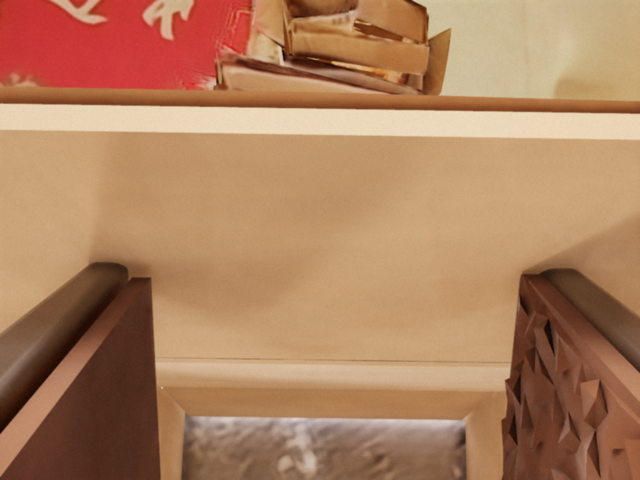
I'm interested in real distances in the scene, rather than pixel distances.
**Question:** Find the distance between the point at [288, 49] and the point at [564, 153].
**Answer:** 1.155 m.

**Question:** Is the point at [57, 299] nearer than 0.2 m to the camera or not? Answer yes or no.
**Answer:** Yes.

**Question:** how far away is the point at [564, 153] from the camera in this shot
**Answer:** 0.054 m.

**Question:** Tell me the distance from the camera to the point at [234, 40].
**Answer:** 1.317 m.

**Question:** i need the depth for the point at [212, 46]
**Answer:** 1.314 m.

